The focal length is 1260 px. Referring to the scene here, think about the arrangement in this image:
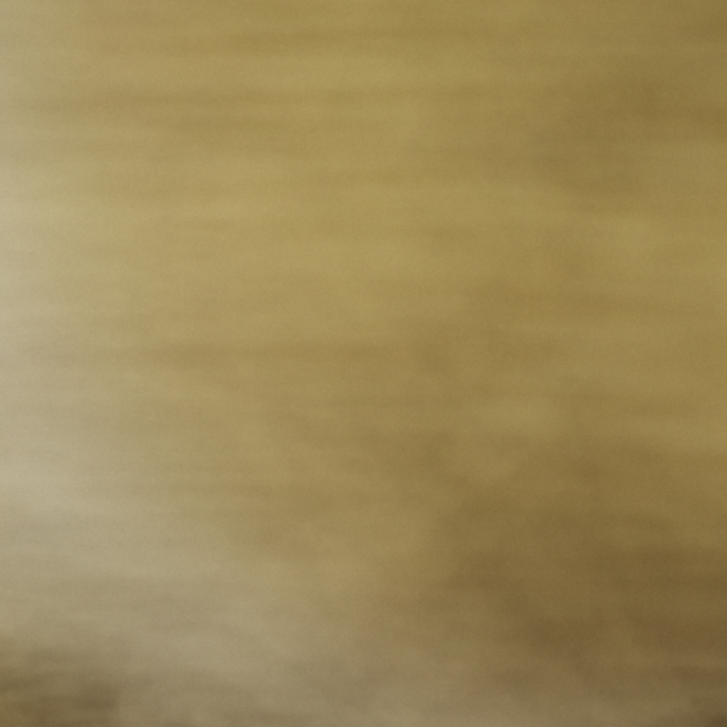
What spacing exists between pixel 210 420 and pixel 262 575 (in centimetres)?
1.3

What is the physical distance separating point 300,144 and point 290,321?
1.3 cm

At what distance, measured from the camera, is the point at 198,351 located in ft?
0.299

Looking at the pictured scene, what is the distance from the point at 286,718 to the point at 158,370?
0.030 metres

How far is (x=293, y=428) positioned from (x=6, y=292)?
0.075ft

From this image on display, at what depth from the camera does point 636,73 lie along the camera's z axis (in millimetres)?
89

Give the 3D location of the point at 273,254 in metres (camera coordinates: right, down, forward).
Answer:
(-0.006, -0.008, 0.090)

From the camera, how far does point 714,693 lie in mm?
100

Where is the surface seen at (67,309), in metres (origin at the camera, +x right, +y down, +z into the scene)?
(-0.021, -0.004, 0.090)

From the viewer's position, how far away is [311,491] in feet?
0.308

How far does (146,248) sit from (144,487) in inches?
0.71

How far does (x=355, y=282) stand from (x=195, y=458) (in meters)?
0.018

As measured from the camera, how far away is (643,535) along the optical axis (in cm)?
9.7

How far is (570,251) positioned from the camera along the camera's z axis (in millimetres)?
91

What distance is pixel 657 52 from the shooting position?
0.291ft

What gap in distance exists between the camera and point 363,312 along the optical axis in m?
0.091

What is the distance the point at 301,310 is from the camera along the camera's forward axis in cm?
9.1

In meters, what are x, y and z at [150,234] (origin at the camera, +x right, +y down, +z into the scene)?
(-0.015, -0.009, 0.089)
